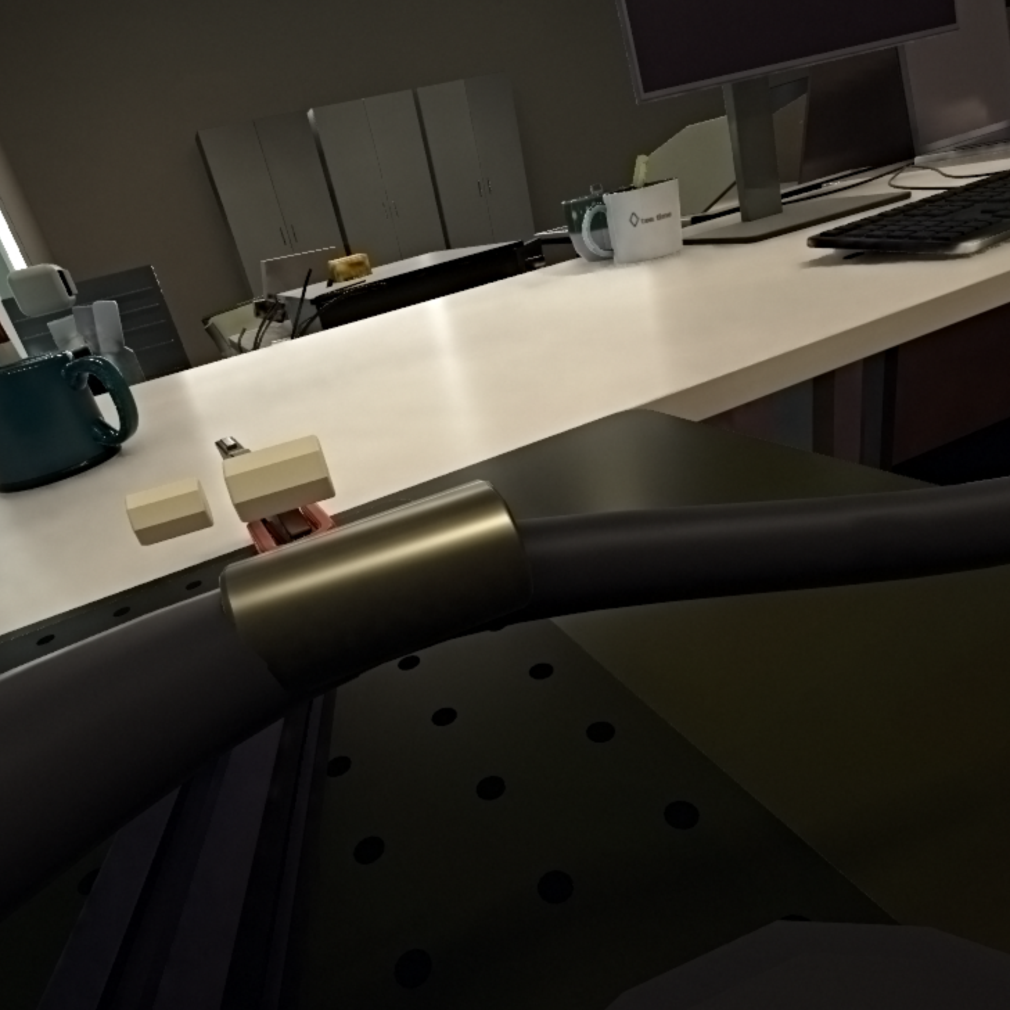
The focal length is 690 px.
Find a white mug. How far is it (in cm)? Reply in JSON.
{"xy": [639, 233], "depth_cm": 93.9}
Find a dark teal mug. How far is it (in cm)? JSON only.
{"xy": [18, 444], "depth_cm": 54.2}
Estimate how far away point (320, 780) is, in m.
0.139
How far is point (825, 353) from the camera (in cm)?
46.1
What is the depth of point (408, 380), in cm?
61.6
